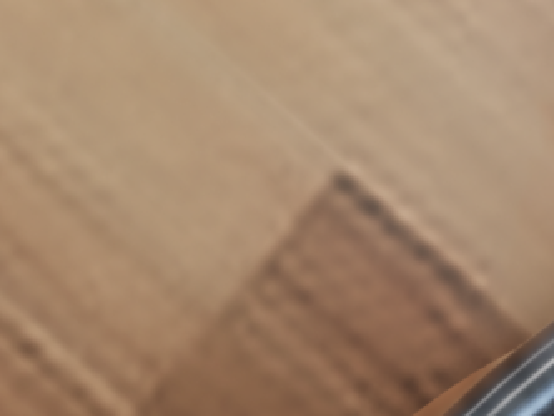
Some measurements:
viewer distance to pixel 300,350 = 11.2 cm.
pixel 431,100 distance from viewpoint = 11.6 cm.
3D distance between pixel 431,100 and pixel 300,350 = 2.6 cm.
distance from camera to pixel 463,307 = 11.5 cm.
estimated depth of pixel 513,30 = 11.9 cm.
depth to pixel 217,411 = 11.0 cm.
